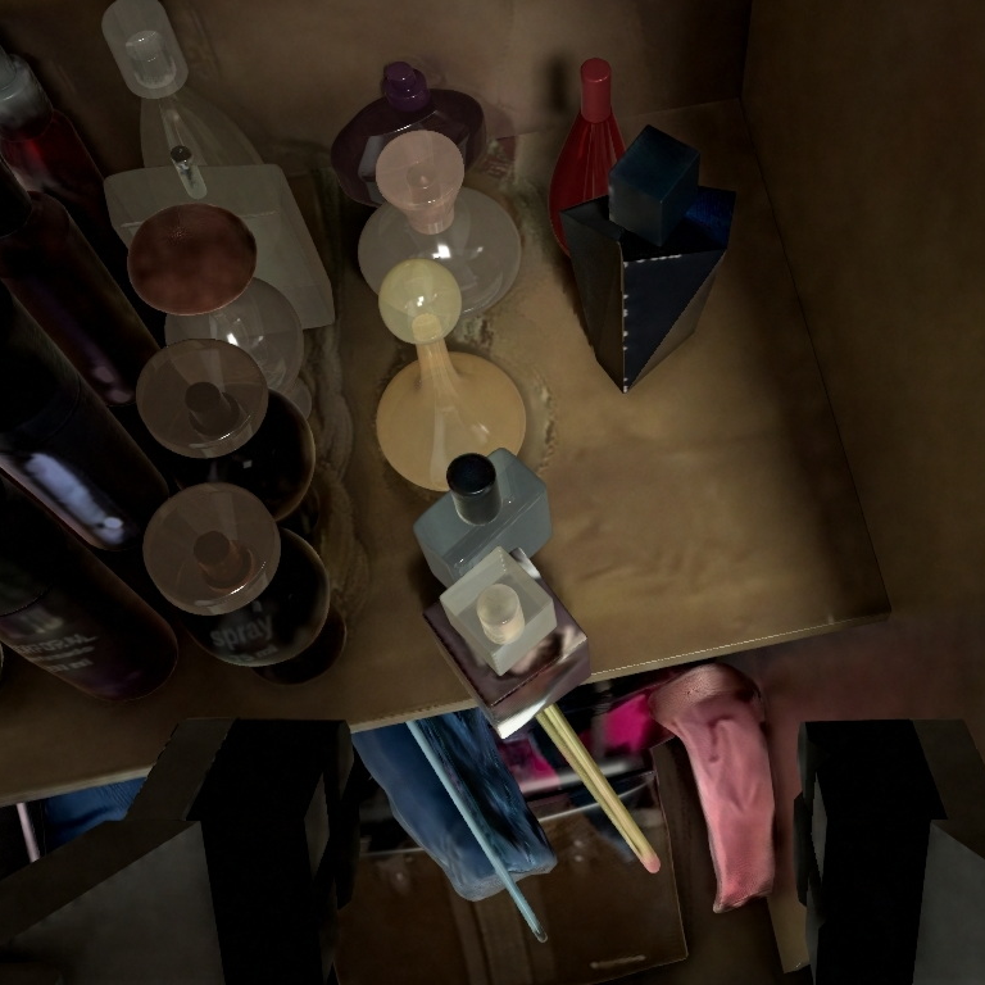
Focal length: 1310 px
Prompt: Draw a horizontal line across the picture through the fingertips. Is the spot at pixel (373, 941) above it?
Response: No

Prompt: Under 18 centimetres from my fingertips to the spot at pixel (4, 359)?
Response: No

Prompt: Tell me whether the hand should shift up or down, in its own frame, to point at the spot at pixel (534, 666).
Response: Down

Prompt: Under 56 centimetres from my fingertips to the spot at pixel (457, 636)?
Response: Yes

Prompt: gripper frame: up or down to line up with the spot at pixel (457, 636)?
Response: Down

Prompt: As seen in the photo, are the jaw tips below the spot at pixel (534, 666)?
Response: Yes

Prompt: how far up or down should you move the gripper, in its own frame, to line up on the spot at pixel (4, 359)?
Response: 7.1 centimetres down

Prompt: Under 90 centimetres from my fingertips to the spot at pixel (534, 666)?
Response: Yes

